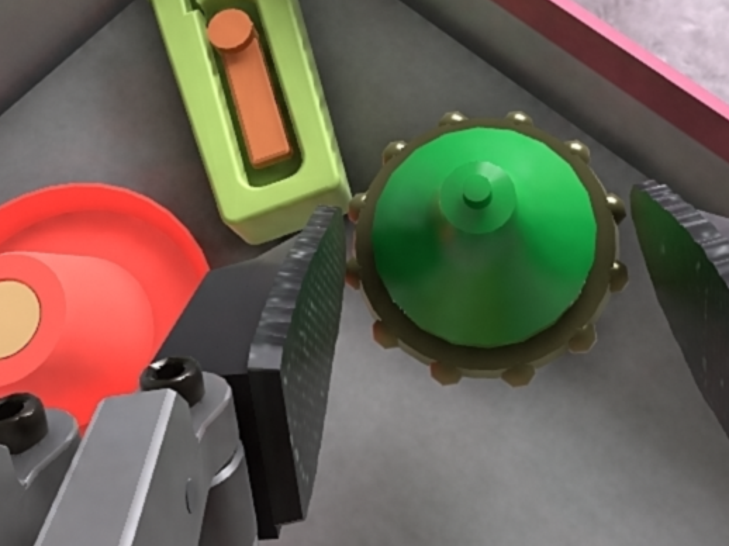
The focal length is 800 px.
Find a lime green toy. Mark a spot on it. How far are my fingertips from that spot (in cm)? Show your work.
Where the fingertips would meet: at (484, 223), depth ≈ 13.8 cm
Lime green toy: at (246, 59), depth ≈ 17.5 cm
Ahead = object depth - fingertip depth = 17.5 - 13.8 = 3.7 cm
Right of the fingertips ≈ -5.0 cm
Down from the fingertips ≈ -3.3 cm
Straight-line distance = √(ahead² + right² + down²) = √(3.7² + (-5.0)² + (-3.3)²) = 7.0 cm
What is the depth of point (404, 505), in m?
0.156
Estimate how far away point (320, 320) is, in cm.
10.3
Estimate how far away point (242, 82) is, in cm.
17.3
